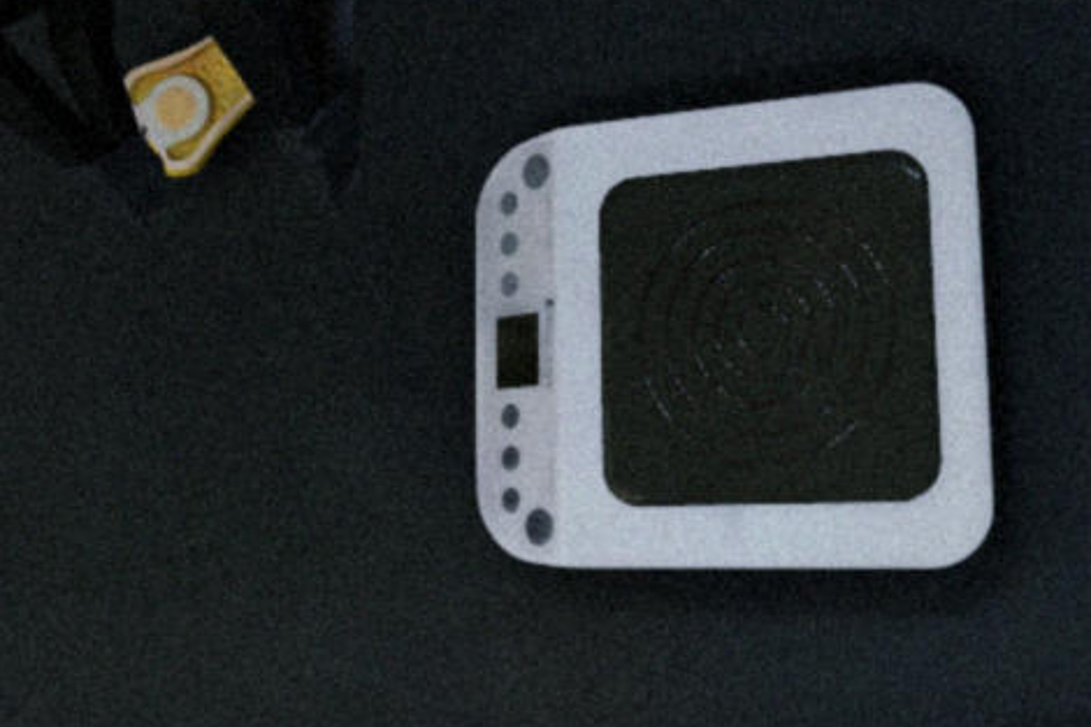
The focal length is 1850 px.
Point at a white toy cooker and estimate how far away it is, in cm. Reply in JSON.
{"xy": [850, 389], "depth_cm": 58.8}
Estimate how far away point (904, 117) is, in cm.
59.3
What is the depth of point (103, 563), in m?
0.763
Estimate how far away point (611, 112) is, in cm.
68.1
